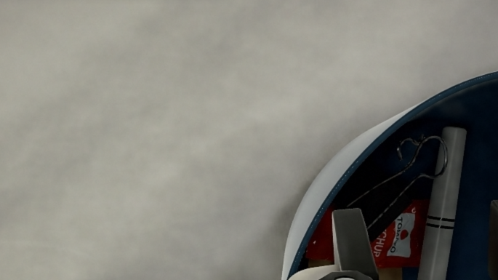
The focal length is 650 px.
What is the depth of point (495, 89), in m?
0.229
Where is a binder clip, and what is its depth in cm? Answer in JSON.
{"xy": [381, 194], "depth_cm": 26.9}
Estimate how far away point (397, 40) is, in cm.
26.3
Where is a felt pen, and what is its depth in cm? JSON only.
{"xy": [438, 223], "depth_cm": 27.2}
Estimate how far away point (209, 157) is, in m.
0.248
